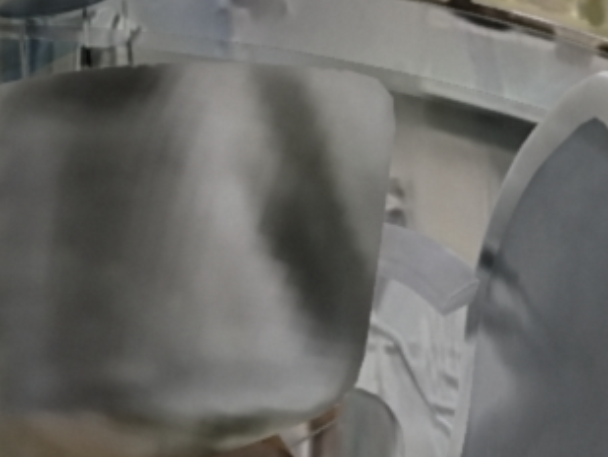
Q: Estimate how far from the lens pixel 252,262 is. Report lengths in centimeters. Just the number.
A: 12.0
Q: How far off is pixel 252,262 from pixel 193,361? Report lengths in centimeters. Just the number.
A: 2.9
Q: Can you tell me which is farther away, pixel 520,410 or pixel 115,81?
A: pixel 520,410
